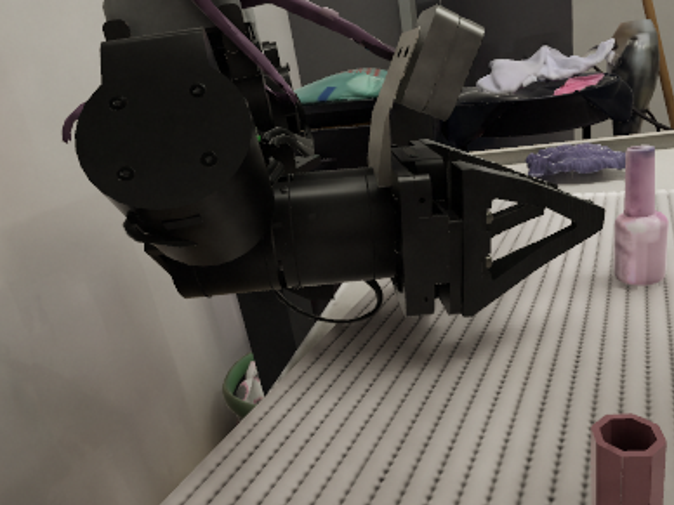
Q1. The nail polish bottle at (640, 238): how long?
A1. 3.8 centimetres.

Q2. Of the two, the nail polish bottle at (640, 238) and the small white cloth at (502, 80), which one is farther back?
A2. The small white cloth.

